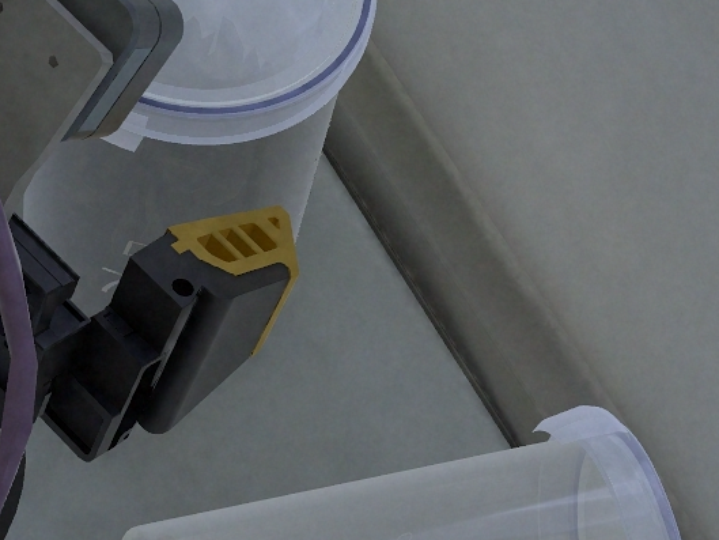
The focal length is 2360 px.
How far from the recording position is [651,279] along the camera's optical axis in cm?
68.4

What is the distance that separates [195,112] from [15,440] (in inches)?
5.88

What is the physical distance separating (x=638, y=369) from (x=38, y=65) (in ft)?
0.757

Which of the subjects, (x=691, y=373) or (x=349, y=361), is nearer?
(x=691, y=373)

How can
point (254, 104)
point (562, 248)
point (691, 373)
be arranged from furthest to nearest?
point (562, 248) → point (691, 373) → point (254, 104)

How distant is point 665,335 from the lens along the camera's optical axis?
689 mm

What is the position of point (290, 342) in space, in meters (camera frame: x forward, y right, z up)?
(0.755, -0.022, -0.023)

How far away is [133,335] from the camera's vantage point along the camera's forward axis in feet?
2.021

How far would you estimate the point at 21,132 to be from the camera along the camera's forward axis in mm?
569

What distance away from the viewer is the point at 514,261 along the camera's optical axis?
756mm

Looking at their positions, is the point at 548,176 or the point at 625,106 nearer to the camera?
the point at 625,106

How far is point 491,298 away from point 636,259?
7.2 centimetres

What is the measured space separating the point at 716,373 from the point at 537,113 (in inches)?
3.89

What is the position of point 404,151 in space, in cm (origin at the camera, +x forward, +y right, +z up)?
(77.3, 1.5, 3.9)

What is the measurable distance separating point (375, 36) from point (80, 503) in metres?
0.191

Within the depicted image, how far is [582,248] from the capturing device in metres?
0.715

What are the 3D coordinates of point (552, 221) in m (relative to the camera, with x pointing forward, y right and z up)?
(0.726, 0.059, 0.015)

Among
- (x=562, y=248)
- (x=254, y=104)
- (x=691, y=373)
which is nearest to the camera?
(x=254, y=104)

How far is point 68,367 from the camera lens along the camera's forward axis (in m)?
0.624

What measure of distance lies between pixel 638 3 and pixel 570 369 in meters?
0.143

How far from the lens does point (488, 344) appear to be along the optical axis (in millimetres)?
744

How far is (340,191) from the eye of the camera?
0.790m

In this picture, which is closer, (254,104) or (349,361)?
(254,104)
